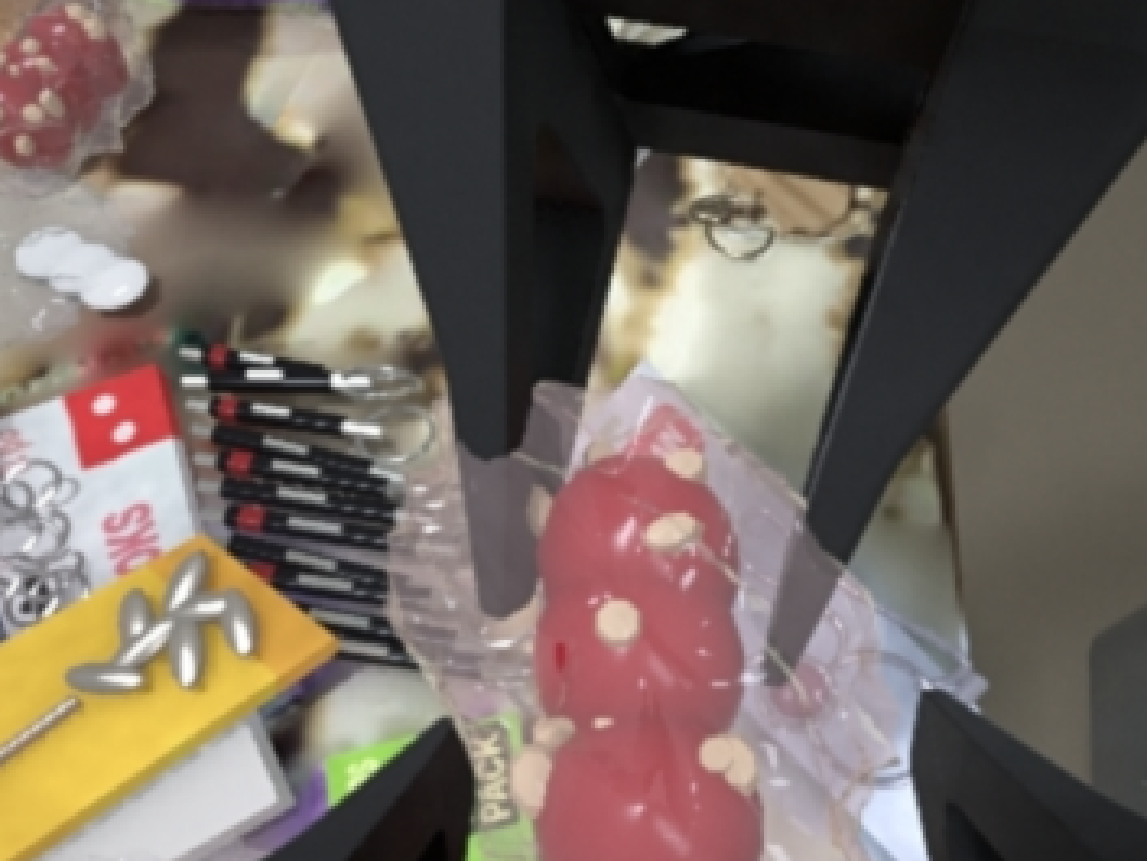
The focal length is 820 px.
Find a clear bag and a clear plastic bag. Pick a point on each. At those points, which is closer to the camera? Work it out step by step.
Clear bag: at (1, 264), depth ≈ 27.4 cm
Clear plastic bag: at (605, 654), depth ≈ 8.9 cm
Compare the depths: 8.9 < 27.4
Closer: clear plastic bag
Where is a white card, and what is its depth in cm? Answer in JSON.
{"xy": [242, 765], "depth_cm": 21.5}
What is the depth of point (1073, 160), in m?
0.074
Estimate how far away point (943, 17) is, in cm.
8.0
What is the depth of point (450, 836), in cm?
10.4
